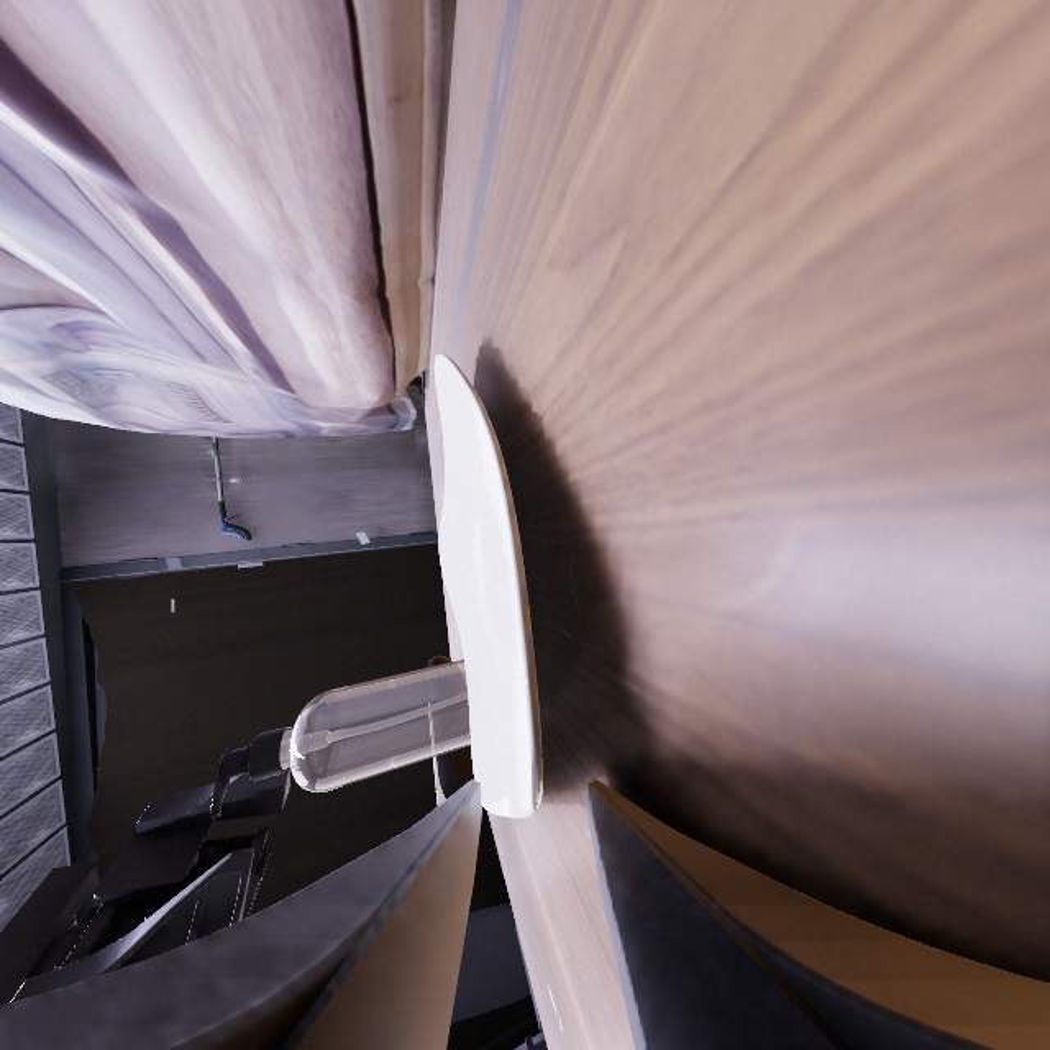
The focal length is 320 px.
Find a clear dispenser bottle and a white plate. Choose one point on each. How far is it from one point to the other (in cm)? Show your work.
Clear dispenser bottle: at (338, 742), depth ≈ 23.2 cm
White plate: at (478, 620), depth ≈ 23.9 cm
Offset in the image plane ≈ 13.2 cm
Depth offset = 23.9 - 23.2 = 0.7 cm
Distance = sqrt(offset in the image plane^2 + depth offset^2) = sqrt(13.2^2 + 0.7^2) = 13.2 cm
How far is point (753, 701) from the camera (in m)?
0.05
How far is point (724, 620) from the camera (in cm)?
4.9
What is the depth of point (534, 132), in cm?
9.2
